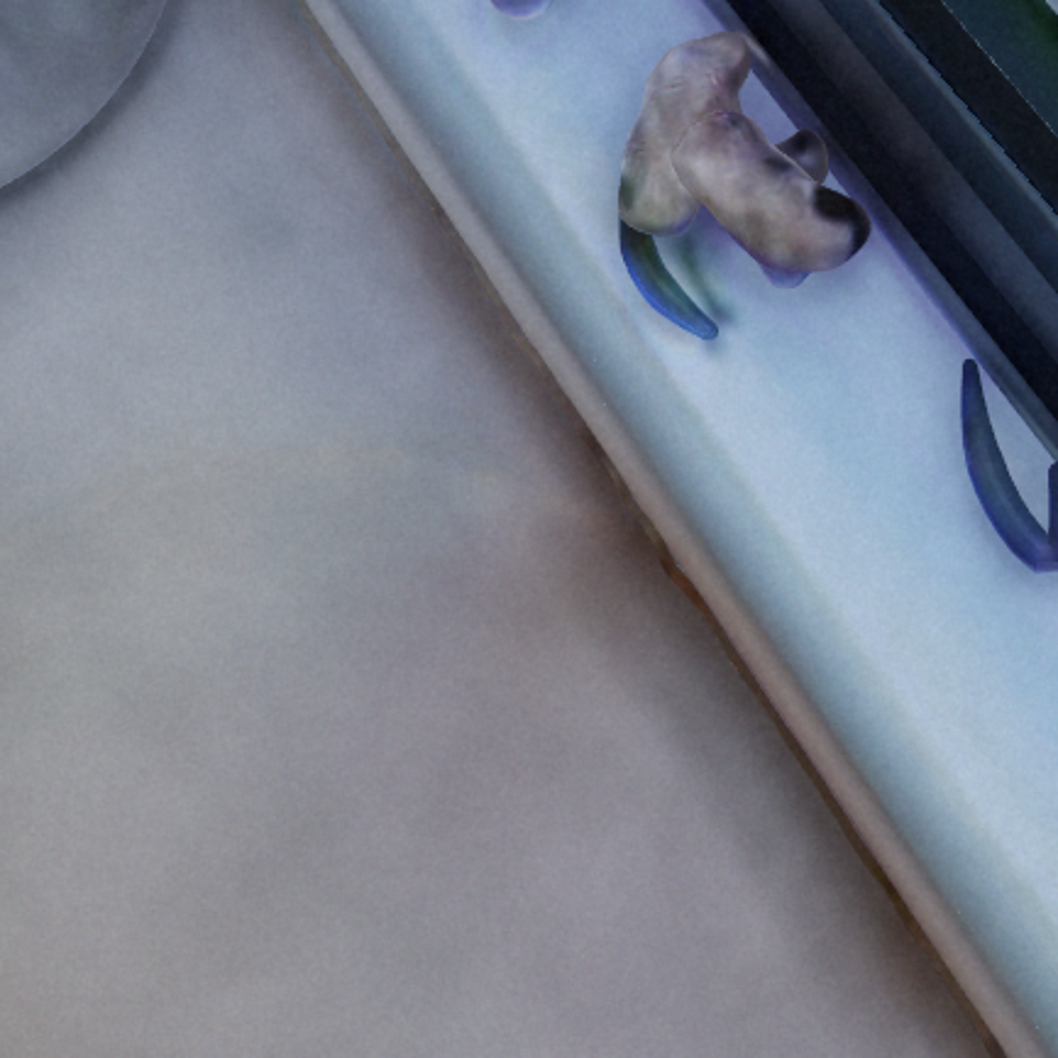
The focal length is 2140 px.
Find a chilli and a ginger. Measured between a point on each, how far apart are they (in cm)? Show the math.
Chilli: pixel (658, 282), depth ≈ 46.7 cm
Ginger: pixel (773, 189), depth ≈ 45.0 cm
Offset across the image ≈ 3.0 cm
Depth offset = 46.7 - 45.0 = 1.7 cm
Distance = sqrt(offset across the image^2 + depth offset^2) = sqrt(3.0^2 + 1.7^2) = 3.4 cm
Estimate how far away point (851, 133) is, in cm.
45.3
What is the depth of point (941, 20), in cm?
40.8
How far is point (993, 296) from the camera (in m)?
0.43
